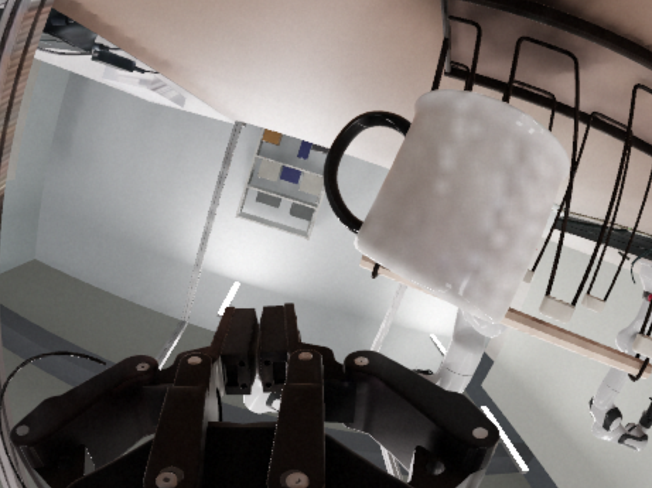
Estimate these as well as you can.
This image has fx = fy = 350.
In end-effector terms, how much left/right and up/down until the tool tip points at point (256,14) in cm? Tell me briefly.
About 1.0 centimeters left and 22.7 centimeters up.
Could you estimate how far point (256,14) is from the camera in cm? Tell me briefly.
29.7 centimeters or so.
